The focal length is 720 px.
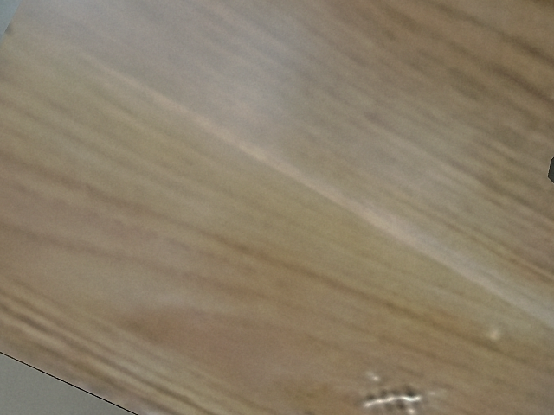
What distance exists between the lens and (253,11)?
0.223 metres

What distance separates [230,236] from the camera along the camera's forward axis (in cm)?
24.9

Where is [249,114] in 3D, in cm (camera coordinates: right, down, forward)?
(-0.9, -3.0, 23.4)

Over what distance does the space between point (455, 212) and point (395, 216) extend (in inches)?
0.83

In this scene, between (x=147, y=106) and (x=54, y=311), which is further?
(x=54, y=311)

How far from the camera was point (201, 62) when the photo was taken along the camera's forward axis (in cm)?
22.8

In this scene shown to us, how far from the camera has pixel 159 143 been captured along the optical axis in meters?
0.236

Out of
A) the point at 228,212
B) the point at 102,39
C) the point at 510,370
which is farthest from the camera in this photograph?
the point at 510,370

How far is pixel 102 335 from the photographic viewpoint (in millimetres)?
259

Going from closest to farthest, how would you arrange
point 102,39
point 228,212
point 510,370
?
point 102,39, point 228,212, point 510,370

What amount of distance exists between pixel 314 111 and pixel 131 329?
10.2 centimetres

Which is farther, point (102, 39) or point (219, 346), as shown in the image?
point (219, 346)

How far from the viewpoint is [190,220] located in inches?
9.67

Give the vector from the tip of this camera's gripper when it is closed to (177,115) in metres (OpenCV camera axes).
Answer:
(-0.030, -0.009, 0.117)

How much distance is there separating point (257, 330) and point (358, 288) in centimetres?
4.0

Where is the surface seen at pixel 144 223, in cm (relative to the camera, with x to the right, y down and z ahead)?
(-4.5, 0.5, 24.5)

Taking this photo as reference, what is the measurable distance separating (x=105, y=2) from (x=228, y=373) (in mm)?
137

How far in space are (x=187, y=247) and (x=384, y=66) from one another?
90mm

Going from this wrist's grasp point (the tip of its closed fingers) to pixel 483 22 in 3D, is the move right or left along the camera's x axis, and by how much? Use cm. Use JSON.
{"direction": "right", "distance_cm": 6.7}

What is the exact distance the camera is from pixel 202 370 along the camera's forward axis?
0.266 meters

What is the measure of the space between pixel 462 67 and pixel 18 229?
0.512 ft

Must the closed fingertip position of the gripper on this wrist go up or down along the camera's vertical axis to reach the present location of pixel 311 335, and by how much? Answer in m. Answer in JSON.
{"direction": "down", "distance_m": 0.068}

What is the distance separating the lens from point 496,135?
0.242m

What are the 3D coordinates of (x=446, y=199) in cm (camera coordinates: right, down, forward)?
(5.8, -0.3, 24.9)

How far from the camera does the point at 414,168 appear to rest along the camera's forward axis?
244 millimetres

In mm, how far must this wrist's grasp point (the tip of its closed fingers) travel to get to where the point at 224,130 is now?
121

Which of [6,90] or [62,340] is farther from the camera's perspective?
[62,340]
